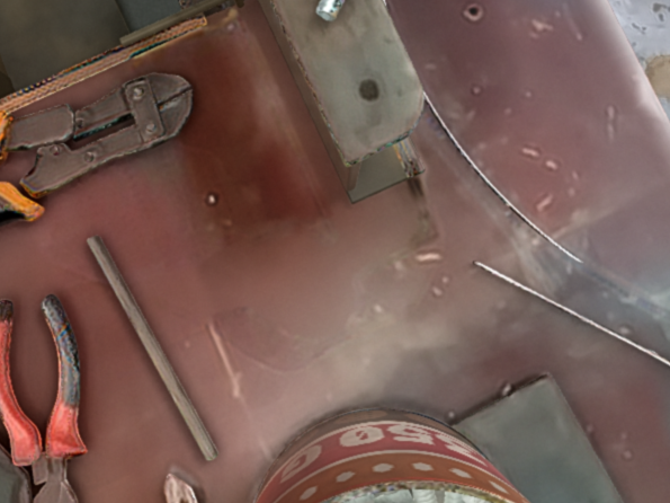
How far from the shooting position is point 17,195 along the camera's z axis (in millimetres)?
380

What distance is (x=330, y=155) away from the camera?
38.7 centimetres

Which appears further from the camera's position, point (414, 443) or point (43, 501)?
point (43, 501)

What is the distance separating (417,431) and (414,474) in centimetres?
8.5

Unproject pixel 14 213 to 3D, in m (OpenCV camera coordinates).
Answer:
(-0.178, -0.021, 0.383)

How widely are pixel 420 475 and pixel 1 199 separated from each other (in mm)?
273

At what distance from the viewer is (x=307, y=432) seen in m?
0.379

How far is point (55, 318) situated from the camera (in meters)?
0.378

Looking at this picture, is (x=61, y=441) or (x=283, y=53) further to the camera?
(x=283, y=53)

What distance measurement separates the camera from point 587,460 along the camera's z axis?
0.384m

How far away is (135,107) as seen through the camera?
0.390 meters

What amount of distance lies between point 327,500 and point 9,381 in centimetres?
23.3

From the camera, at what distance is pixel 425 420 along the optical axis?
368mm

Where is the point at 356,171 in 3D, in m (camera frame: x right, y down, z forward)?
(0.010, -0.038, 0.337)

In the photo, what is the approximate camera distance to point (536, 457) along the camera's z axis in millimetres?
384

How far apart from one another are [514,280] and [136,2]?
0.832 metres

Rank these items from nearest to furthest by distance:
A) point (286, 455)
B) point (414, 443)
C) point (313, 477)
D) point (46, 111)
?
1. point (313, 477)
2. point (414, 443)
3. point (286, 455)
4. point (46, 111)
